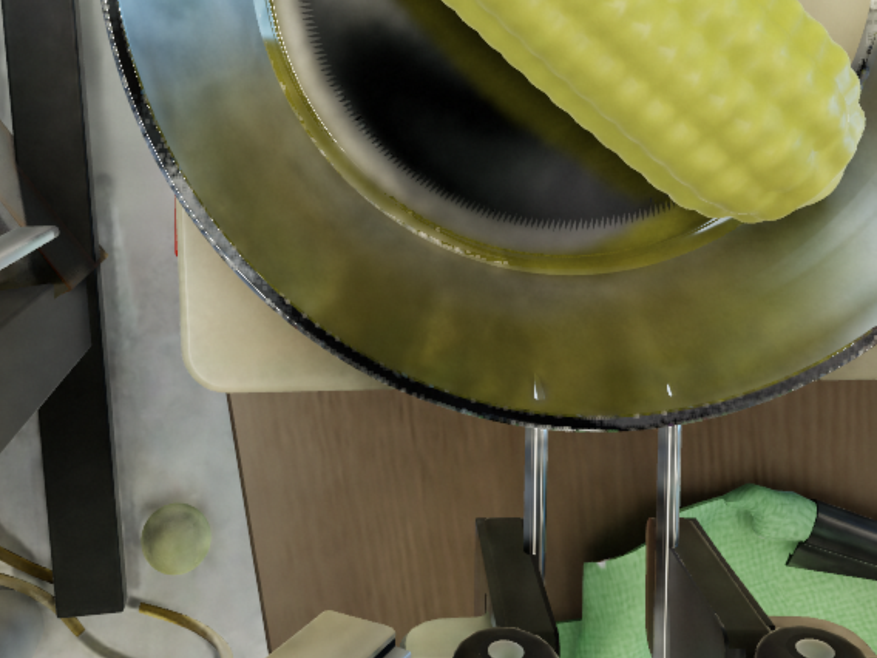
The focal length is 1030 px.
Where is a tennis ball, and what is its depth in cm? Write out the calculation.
Position in the image: (178, 539)
Endpoints: (140, 539), (211, 539)
Size in the image = 211 − 140 = 71 px
Real size ≈ 6.5 cm
Distance from the camera = focal length × real size / size in the image = 1030 × 6.5 / 71 = 94.3 cm
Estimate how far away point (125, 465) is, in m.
0.992
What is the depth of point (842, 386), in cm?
28.9
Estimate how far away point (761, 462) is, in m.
0.290
